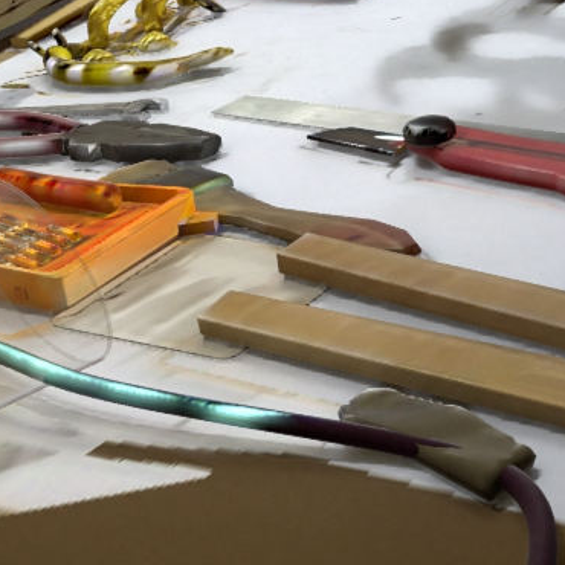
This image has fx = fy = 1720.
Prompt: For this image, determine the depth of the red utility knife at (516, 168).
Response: ~73.0 centimeters

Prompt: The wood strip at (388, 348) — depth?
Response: ~59.1 centimeters

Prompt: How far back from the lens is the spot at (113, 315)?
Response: ~67.2 centimeters

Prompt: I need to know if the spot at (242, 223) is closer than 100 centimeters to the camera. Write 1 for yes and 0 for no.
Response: 1

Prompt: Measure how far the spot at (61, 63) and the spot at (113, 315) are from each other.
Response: ~32.6 centimeters

